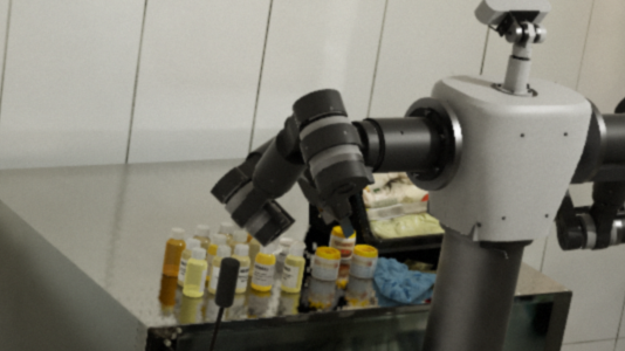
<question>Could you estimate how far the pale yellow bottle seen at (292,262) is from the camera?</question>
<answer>about 12.8 feet</answer>
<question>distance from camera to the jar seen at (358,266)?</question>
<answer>about 13.3 feet</answer>
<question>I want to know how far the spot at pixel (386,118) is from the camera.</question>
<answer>about 11.2 feet</answer>
